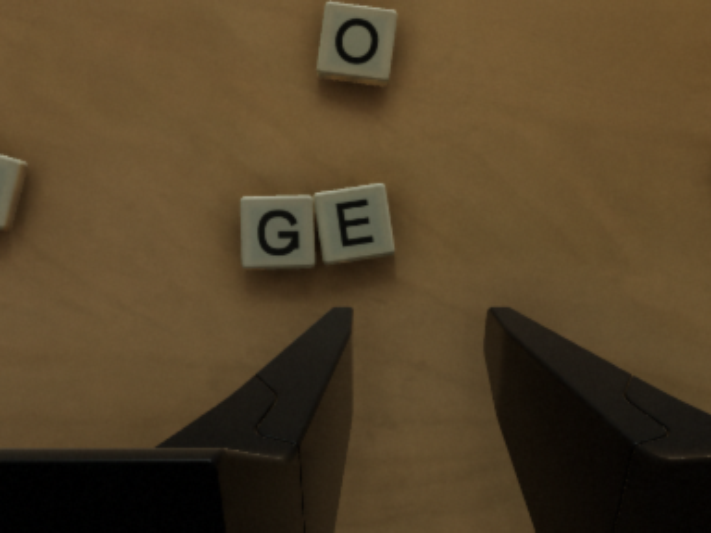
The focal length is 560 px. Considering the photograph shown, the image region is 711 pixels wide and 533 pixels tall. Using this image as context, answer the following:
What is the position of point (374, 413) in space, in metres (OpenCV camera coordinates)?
(0.005, 0.039, 0.146)

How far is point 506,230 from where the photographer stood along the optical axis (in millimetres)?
145

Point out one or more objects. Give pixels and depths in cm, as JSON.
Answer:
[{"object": "letter tile", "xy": [345, 56], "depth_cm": 14.1}]

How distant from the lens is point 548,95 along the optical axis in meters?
0.145

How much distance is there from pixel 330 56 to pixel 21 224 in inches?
3.61

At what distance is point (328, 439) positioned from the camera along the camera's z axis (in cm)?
7.8

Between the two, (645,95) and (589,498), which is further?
(645,95)

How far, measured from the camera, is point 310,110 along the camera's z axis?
0.478 ft

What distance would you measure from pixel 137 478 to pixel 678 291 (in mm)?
146

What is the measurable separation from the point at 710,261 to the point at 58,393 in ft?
0.570

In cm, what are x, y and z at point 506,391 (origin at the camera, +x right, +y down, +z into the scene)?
(2.6, 2.1, 9.6)

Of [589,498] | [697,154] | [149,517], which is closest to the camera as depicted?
[149,517]

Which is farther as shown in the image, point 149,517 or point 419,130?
point 419,130

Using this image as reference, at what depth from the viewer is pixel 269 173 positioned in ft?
0.479

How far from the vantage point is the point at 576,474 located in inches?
2.85

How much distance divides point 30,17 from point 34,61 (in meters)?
0.012

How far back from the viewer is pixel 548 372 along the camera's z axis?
0.079 m

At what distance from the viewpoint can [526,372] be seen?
0.284ft
